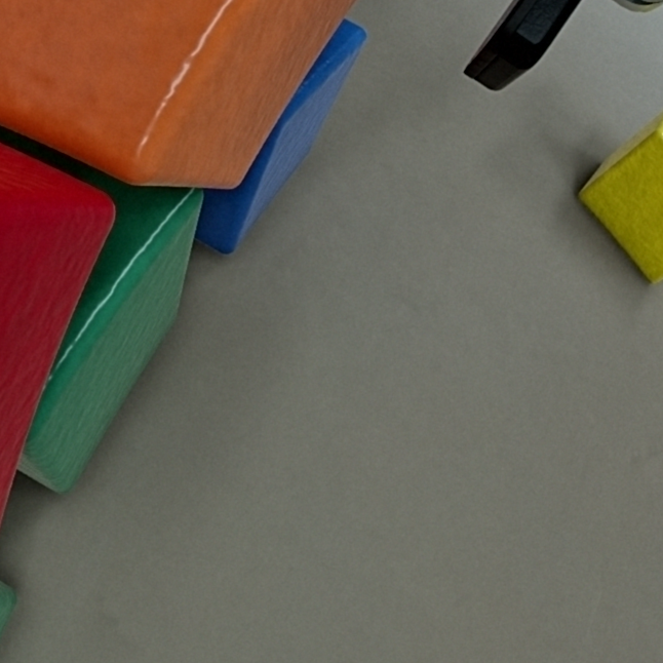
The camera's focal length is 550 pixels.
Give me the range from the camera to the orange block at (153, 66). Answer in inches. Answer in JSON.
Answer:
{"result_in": 1.9}
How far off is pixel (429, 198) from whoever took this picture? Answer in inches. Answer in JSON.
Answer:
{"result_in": 6.8}
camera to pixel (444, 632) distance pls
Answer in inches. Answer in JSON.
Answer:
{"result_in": 4.5}
